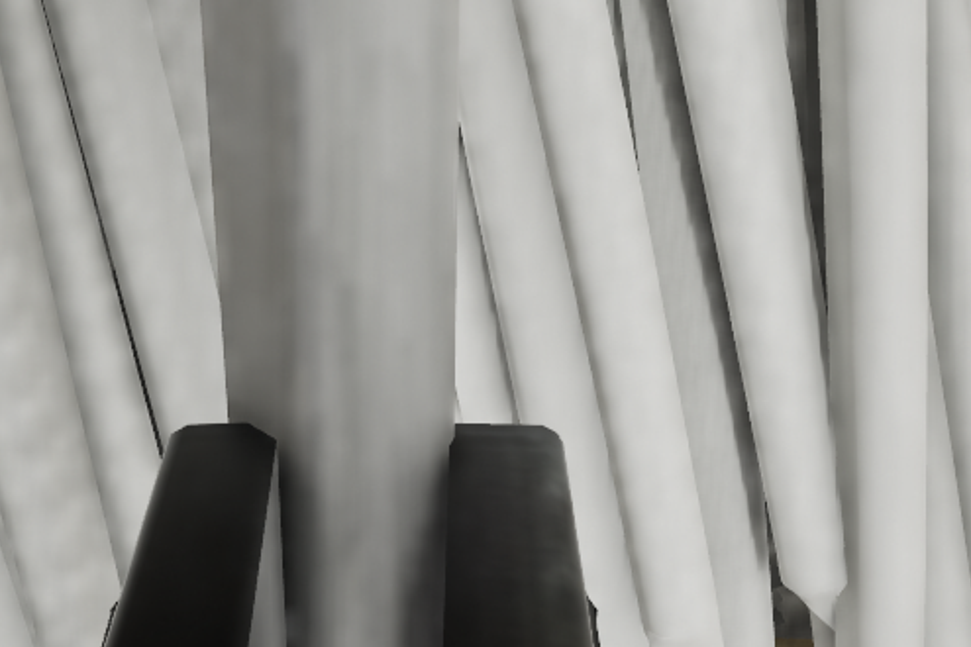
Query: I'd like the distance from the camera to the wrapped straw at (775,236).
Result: 7.7 inches
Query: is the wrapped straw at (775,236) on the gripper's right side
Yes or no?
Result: yes
